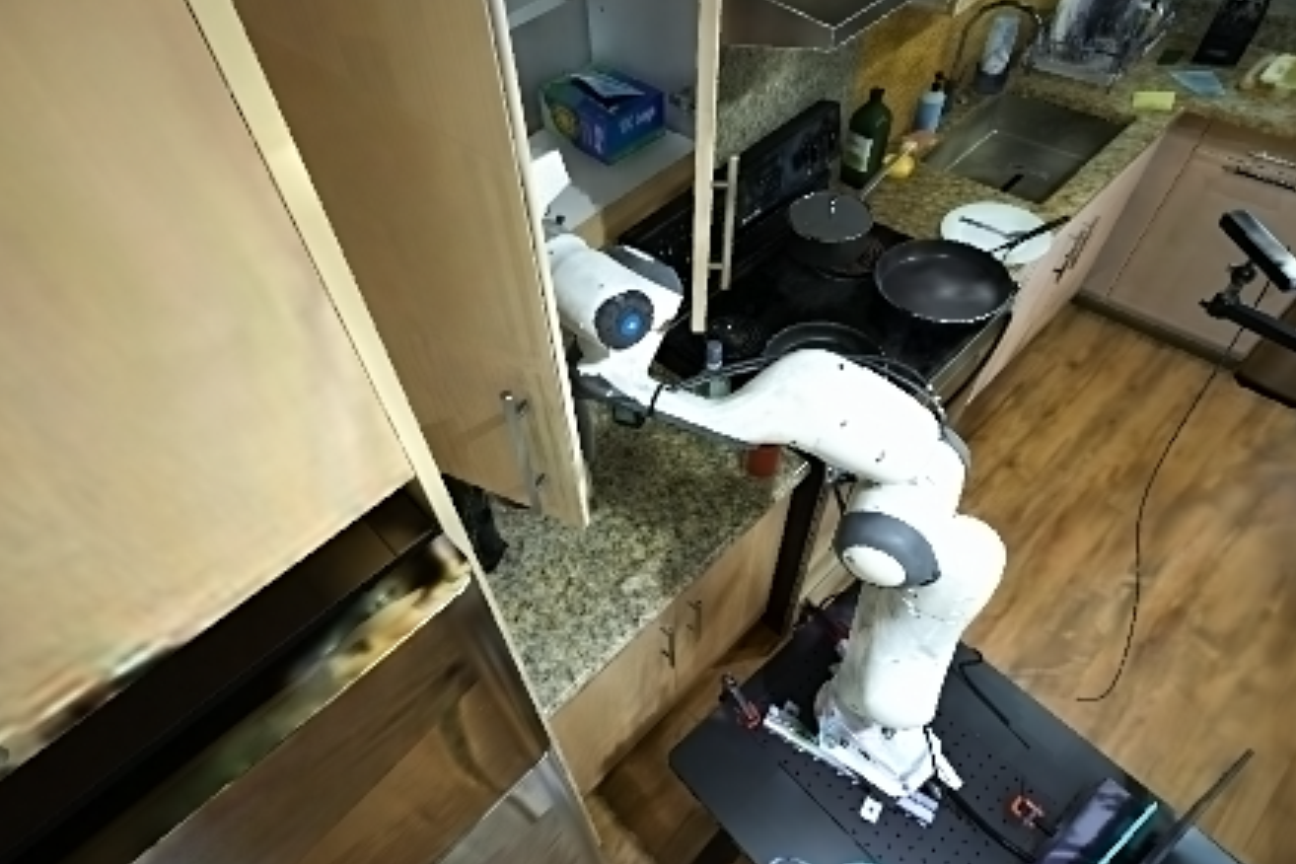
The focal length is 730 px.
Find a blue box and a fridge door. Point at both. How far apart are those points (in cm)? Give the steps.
Blue box: at (613, 119), depth ≈ 120.5 cm
Fridge door: at (409, 738), depth ≈ 68.7 cm
Gap in the image plane ≈ 85.2 cm
Depth gap = 120.5 − 68.7 = 51.8 cm
Straight-line distance = √(gap in the image plane² + depth gap²) = √(85.2² + 51.8²) = 99.7 cm
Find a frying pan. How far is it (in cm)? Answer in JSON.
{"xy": [912, 276], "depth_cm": 185.9}
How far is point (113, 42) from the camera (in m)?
0.319
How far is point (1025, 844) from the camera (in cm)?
123.6
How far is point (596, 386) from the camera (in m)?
0.857
